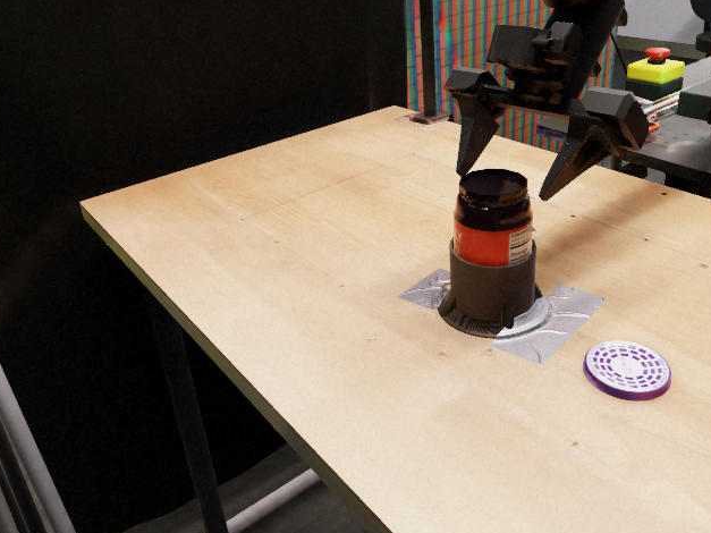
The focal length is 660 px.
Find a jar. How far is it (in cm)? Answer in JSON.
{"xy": [500, 233], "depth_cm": 57.2}
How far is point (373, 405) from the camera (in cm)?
53.7
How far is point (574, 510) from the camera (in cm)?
43.3
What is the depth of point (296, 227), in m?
0.834
